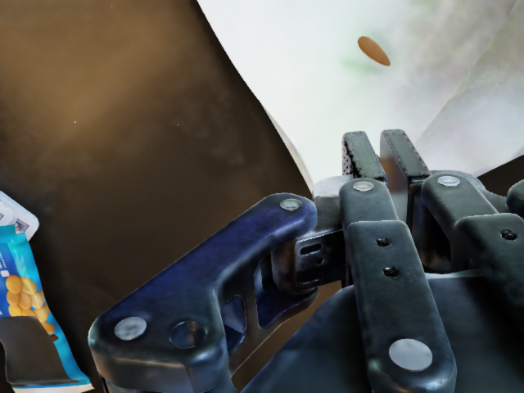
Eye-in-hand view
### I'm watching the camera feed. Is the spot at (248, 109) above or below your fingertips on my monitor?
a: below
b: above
b

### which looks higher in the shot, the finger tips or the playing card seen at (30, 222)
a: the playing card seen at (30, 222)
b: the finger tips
b

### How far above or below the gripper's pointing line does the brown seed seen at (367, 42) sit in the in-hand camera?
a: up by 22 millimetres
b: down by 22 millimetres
a

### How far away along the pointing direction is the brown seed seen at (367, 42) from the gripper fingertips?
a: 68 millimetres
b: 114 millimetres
a

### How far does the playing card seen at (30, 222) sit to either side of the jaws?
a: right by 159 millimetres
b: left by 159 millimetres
b

